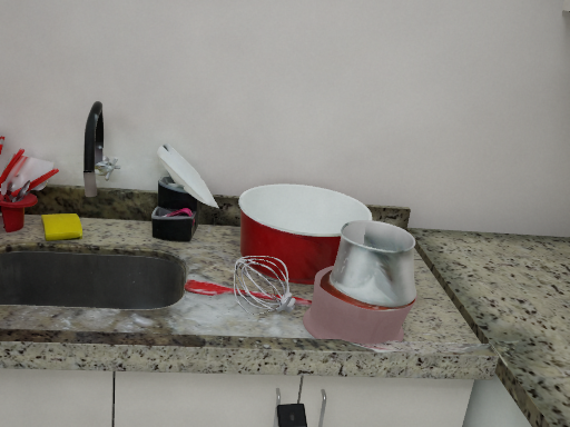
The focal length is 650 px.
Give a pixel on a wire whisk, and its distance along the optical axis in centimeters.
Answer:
(291, 306), 129.8 centimeters

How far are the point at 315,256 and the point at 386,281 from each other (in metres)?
0.233

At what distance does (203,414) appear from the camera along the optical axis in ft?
4.124

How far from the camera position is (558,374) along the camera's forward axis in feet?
3.876

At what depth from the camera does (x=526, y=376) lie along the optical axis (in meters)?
1.163

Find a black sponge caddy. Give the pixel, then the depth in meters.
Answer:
(172,225), 1.542 meters

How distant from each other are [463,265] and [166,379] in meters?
0.776

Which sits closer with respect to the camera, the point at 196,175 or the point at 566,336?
the point at 566,336

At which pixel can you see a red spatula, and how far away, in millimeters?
(205,289), 1343 millimeters

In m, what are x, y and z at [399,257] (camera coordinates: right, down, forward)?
(0.212, 0.082, 1.201)

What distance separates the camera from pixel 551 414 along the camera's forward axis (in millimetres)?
1068

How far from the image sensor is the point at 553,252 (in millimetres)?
1721

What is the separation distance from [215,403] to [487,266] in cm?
75.5

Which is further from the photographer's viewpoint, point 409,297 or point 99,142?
point 99,142

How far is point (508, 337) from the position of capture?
1283mm

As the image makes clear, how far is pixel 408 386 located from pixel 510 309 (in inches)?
11.64

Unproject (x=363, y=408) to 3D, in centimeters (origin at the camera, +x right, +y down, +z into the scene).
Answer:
(15.7, 39.1, 129.8)

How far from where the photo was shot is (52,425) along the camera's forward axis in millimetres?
1226

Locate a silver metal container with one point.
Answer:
[370,250]

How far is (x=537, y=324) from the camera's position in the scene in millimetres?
1348

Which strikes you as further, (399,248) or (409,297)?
(399,248)

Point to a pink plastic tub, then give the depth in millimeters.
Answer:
(324, 318), 1221 millimeters

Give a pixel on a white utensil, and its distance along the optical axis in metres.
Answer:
(175, 168), 1.561 metres
